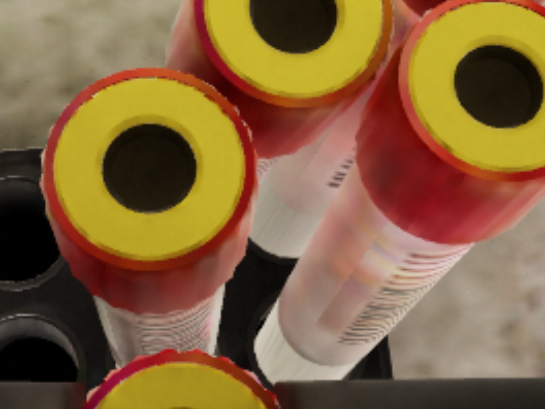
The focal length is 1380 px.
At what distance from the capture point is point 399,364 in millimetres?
203

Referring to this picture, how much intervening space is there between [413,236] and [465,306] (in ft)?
0.312

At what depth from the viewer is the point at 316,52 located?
0.320 feet

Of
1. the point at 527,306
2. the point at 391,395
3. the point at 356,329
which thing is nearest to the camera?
the point at 391,395

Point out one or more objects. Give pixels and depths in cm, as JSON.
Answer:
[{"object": "red capped tube", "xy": [461, 164], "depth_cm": 9.6}]

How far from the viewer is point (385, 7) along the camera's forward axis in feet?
0.326

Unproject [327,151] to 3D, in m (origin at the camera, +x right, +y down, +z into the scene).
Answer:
(0.006, -0.006, 0.148)

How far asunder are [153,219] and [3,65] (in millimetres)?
119

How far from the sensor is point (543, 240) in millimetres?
209

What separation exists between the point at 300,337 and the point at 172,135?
0.216 ft

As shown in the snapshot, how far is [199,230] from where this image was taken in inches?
3.64

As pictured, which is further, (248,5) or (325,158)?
(325,158)

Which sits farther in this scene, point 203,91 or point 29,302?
point 29,302

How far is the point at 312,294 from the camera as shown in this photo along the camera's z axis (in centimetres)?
14.3

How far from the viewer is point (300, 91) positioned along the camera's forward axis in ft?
0.317

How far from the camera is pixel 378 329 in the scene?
5.71 inches

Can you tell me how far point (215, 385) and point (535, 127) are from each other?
0.029 meters

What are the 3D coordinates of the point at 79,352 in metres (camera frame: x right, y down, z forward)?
(-0.024, 0.019, 0.174)
